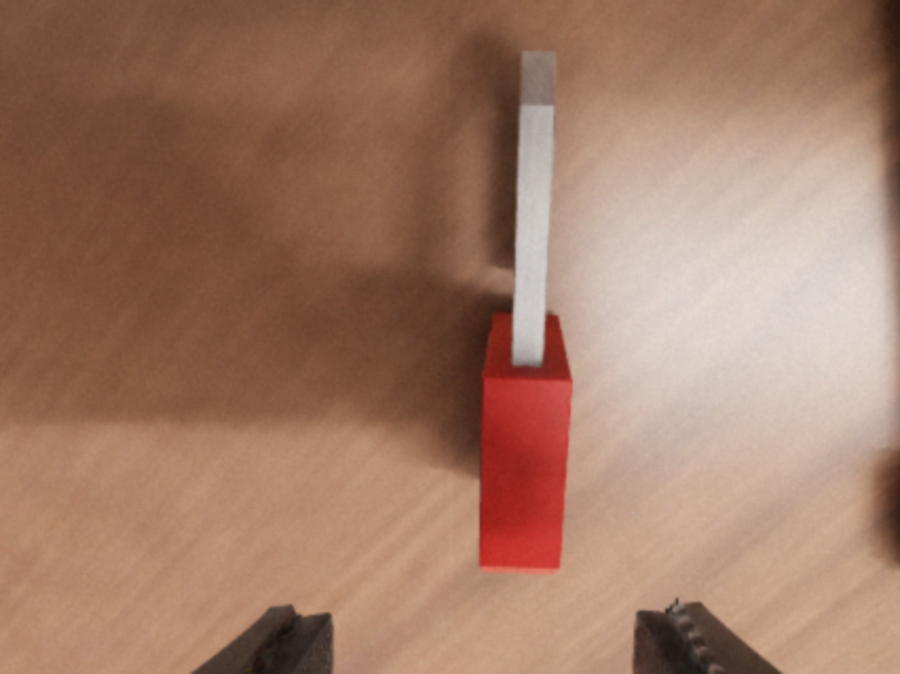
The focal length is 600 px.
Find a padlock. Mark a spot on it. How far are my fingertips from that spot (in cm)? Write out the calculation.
Where the fingertips would meet: pixel (483, 647), depth ~ 8.6 cm
Padlock: pixel (531, 413), depth ~ 10.7 cm
Ahead = object depth - fingertip depth = 10.7 - 8.6 = 2.1 cm
Right of the fingertips ~ 0.7 cm
Down from the fingertips ~ -3.1 cm
Straight-line distance = sqrt(ahead**2 + right**2 + down**2) = sqrt(2.1**2 + 0.7**2 + (-3.1)**2) = 3.8 cm
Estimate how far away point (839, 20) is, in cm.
12.5
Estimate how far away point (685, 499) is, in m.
0.161
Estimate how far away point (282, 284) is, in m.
0.144
